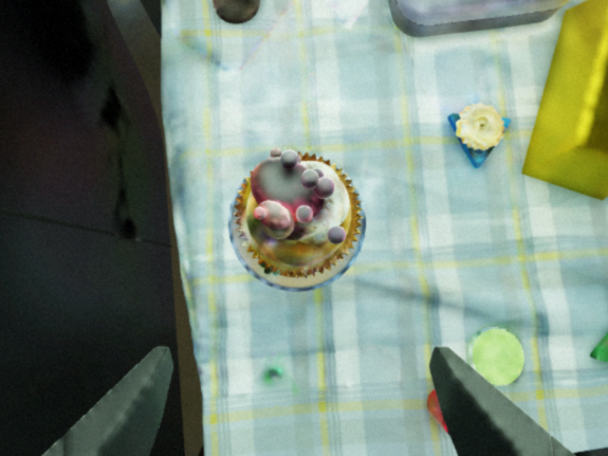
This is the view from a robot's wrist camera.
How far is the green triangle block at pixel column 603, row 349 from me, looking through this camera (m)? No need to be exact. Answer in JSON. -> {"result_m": 0.29}
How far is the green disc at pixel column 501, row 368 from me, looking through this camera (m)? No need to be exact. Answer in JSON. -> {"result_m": 0.28}
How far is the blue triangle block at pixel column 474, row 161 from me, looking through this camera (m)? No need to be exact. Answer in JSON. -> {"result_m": 0.30}
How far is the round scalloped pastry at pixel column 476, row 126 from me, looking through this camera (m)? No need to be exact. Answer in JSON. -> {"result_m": 0.30}
